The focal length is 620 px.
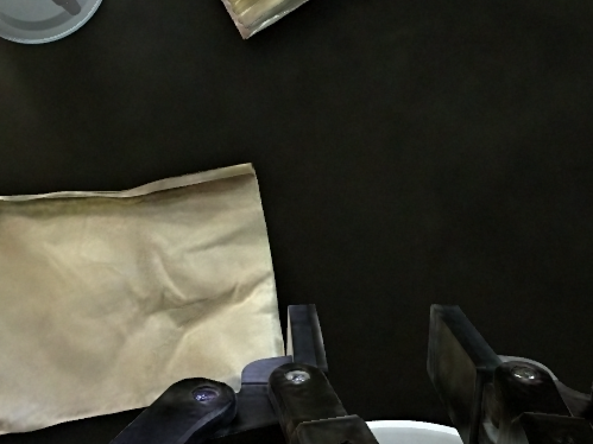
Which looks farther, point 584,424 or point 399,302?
point 399,302

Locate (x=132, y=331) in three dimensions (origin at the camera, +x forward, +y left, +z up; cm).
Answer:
(26.9, 7.1, -4.8)

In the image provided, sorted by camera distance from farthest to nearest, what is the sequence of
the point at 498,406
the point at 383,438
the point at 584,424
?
the point at 383,438
the point at 498,406
the point at 584,424

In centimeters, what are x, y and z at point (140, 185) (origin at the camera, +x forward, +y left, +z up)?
(27.3, 6.9, 1.6)

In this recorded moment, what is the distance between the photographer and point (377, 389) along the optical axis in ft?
0.870

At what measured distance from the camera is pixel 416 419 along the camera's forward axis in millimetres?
263

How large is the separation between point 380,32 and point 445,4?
0.106 ft

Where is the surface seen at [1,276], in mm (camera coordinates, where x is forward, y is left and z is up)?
(272, 130, -24)

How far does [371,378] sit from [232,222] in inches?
3.56

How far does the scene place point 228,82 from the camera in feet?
0.927

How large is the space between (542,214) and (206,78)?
16.2cm

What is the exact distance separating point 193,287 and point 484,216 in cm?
13.1

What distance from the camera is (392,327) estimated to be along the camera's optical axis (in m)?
0.268

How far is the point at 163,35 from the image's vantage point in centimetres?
28.6

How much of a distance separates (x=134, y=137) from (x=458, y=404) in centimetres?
19.2

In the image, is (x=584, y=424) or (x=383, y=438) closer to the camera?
(x=584, y=424)

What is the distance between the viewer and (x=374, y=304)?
0.269m

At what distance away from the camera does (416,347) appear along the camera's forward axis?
0.875 feet

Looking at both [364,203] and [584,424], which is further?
[364,203]

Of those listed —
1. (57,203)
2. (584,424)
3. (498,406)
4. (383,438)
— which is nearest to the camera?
(584,424)

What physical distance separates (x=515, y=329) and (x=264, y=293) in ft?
0.357

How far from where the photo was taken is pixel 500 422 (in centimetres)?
12.1

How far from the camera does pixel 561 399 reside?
0.390 ft
